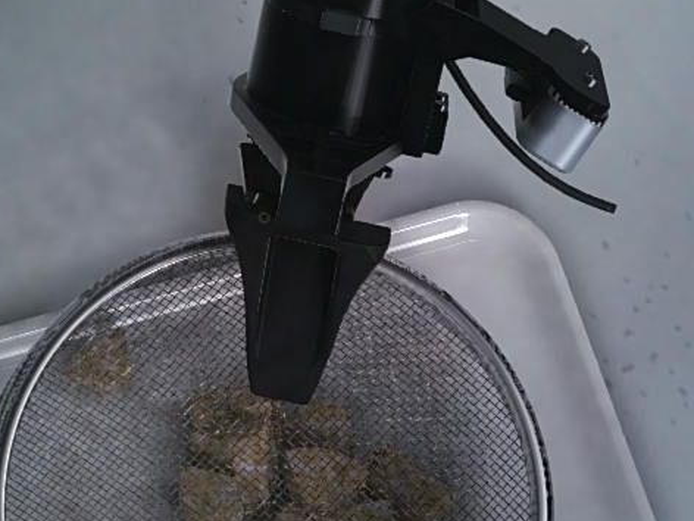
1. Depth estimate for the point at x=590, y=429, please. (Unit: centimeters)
about 115.1 centimetres
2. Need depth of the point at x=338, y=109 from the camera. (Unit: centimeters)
about 103.8 centimetres
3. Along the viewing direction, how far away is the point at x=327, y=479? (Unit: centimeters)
about 111.1 centimetres
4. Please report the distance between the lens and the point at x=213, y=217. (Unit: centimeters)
about 117.3 centimetres
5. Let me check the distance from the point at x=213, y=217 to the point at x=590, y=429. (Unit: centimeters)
about 16.3 centimetres
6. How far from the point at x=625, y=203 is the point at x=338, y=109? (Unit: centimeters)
about 19.1 centimetres
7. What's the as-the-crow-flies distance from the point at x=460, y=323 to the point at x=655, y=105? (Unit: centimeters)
about 17.1 centimetres
